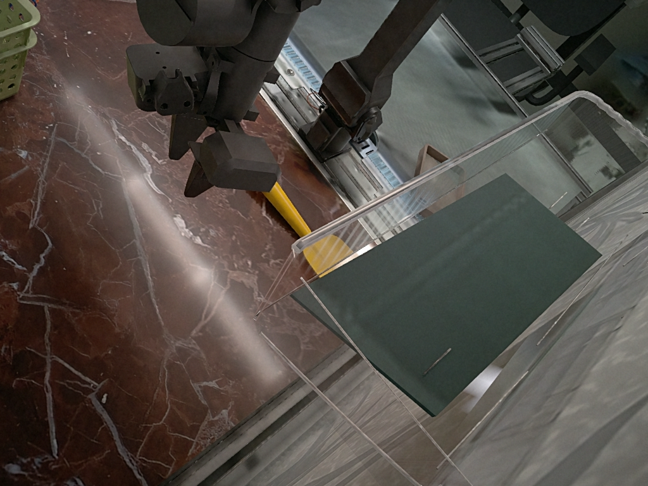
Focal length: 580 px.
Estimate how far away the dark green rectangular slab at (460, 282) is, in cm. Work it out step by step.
Actual size: about 9.3 cm
Endpoints: (407, 228), (515, 339)
Apparent size = sqrt((515 - 407)^2 + (339 - 228)^2) = 155 px
Distance = focal length * actual size / apparent size = 580 * 9.3 / 155 = 34.8 cm
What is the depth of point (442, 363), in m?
0.314
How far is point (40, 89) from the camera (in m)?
0.670
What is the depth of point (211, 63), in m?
0.463
